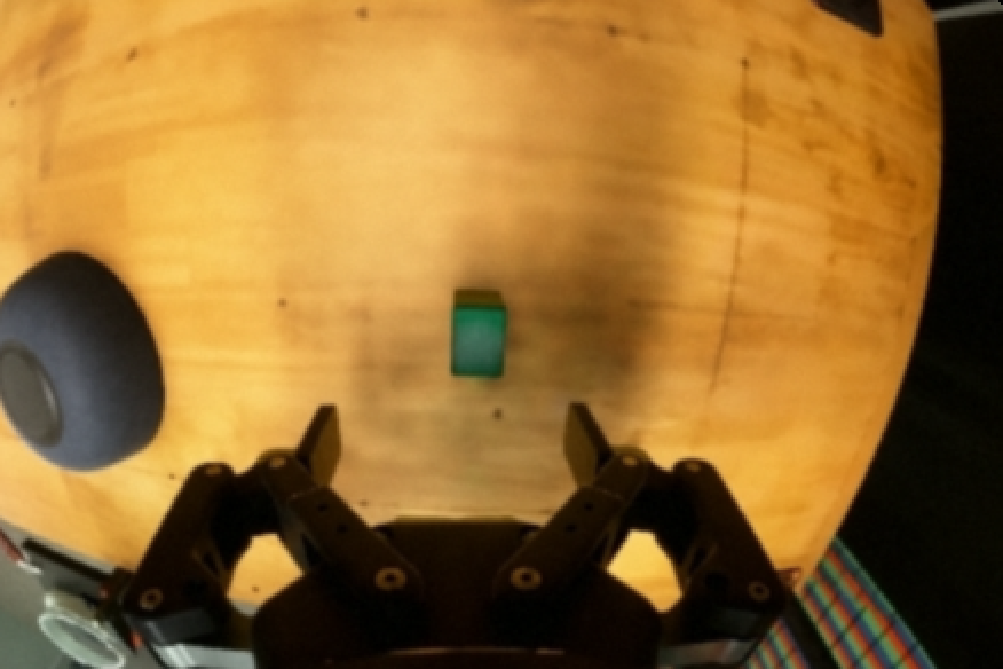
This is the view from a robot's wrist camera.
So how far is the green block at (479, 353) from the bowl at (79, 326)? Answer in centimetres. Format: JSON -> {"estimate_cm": 23.8}
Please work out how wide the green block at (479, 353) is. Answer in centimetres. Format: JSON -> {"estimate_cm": 2.6}
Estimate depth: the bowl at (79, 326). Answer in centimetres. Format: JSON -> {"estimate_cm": 21.1}
